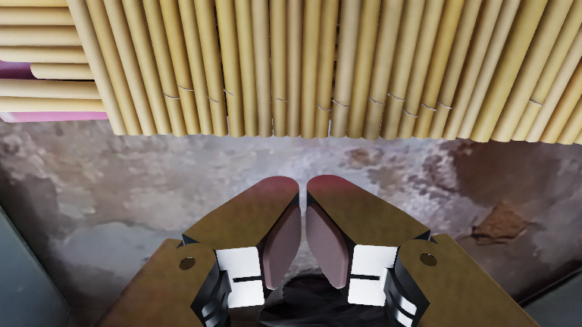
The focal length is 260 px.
Depth-wise, how much farther is the point at 282,169 than the point at 453,244 in centimeters?
42.4 centimetres

Depth-wise, how much farther is the point at 408,200 than the point at 511,48 in centimeters?
43.2 centimetres

Depth-wise, how much farther is the point at 118,215 than the point at 311,223 in centimeters?
47.3 centimetres

how far is it the point at 311,223 to the point at 118,215
[centimeters]
62.4 centimetres

